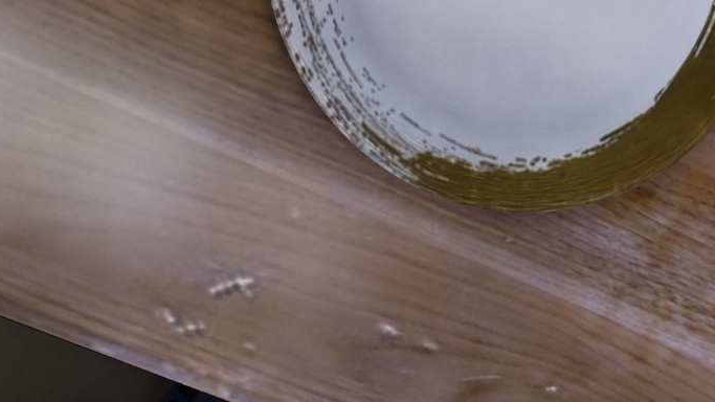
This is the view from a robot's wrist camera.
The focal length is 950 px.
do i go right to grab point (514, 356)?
yep

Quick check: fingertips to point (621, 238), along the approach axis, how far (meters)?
0.341 meters

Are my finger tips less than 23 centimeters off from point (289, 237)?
nope

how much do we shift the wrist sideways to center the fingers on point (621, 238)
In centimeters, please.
right by 15.0 centimeters

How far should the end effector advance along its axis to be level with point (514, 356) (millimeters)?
316 millimeters

